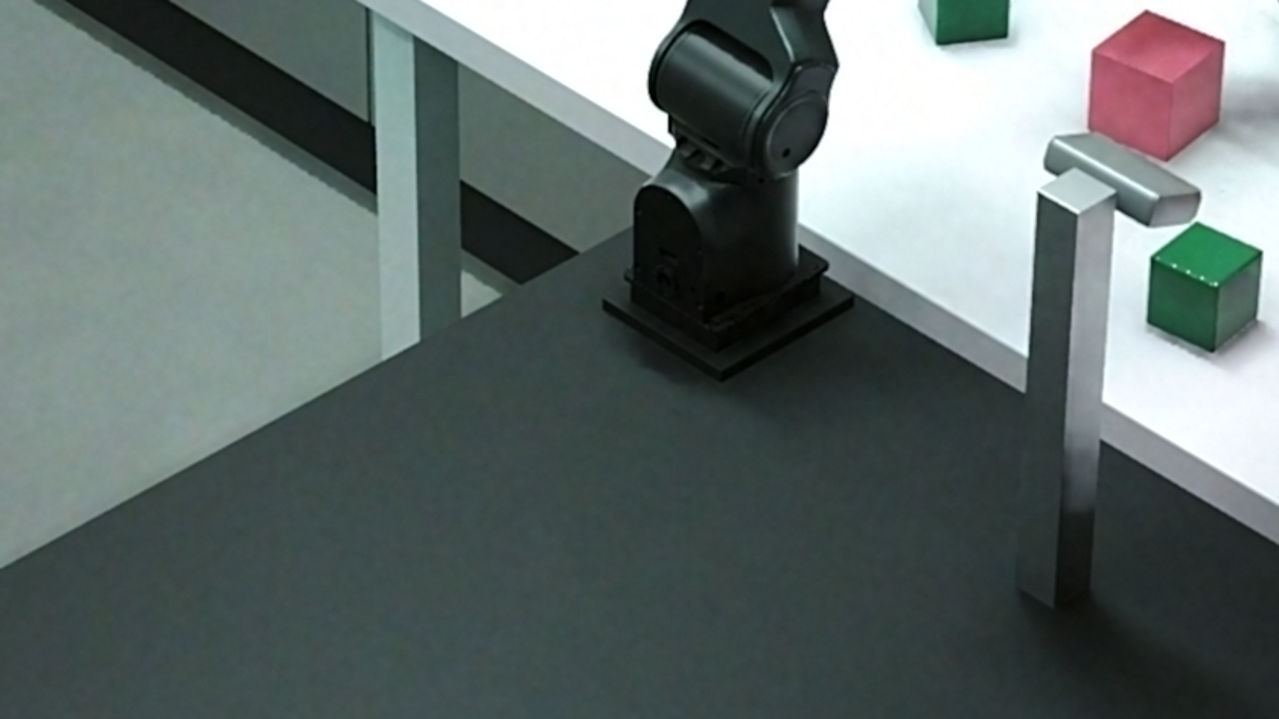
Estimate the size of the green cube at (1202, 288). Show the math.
Actual size ≈ 6.7 cm
Endpoints: (1180, 339), (1227, 234)
Size in pixels = √((1227 − 1180)² + (339 − 234)²) = 115 px
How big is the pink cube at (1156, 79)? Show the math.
Actual size ≈ 8.3 cm
Endpoints: (1129, 147), (1180, 22)
Size in pixels = √((1180 − 1129)² + (147 − 22)²) = 135 px
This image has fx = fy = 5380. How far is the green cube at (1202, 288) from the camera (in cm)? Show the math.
Depth = focal length × actual size / size in pixels = 5380 × 6.7 / 115 = 313.4 cm
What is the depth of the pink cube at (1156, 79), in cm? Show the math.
Depth = focal length × actual size / size in pixels = 5380 × 8.3 / 135 = 330.8 cm
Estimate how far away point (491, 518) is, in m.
2.977
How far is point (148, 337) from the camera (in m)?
4.362
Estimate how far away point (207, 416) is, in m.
4.276
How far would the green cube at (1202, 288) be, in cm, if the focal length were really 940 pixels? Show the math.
Depth = focal length × actual size / size in pixels = 940 × 6.7 / 115 = 54.8 cm
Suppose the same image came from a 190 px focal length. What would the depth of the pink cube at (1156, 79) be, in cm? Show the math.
Depth = focal length × actual size / size in pixels = 190 × 8.3 / 135 = 11.7 cm
